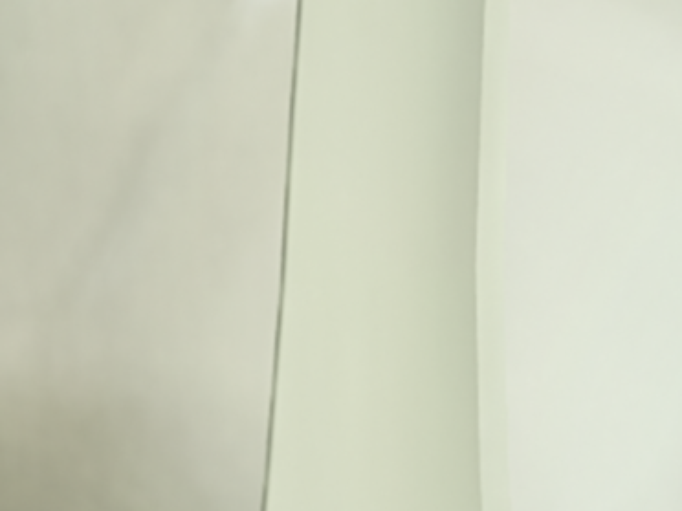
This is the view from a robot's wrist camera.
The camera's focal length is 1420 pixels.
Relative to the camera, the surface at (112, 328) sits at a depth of 0.198 m.
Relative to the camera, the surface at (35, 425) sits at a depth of 0.189 m.
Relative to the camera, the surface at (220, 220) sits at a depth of 0.202 m.
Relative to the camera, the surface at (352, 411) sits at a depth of 0.079 m.
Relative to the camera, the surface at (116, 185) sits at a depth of 0.199 m.
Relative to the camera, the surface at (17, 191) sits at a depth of 0.190 m.
